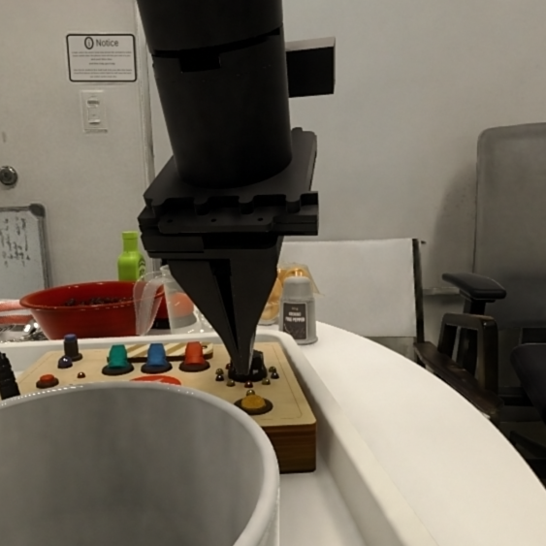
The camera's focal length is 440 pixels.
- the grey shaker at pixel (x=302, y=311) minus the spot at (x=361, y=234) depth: -3.3 feet
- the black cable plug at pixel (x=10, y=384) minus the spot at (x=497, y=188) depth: -3.6 feet
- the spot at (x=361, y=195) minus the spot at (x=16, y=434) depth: 4.4 feet
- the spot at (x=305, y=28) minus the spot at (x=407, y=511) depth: 3.9 feet
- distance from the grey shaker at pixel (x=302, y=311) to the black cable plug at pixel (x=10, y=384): 1.0 feet
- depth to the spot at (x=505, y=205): 4.3 feet
